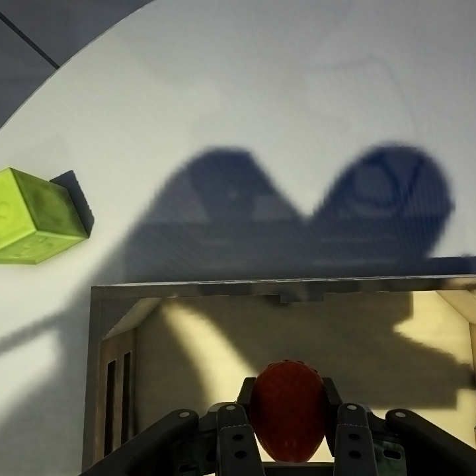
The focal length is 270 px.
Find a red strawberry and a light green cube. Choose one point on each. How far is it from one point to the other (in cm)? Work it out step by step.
Red strawberry: pixel (282, 432), depth ≈ 12.4 cm
Light green cube: pixel (39, 217), depth ≈ 20.5 cm
Offset across the image ≈ 21.1 cm
Depth offset = 20.5 − 12.4 = 8.1 cm
Total distance = √(offset across the image² + depth offset²) = √(21.1² + 8.1²) = 22.6 cm
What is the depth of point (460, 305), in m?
0.214
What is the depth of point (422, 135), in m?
0.253
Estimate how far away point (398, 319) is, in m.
0.229
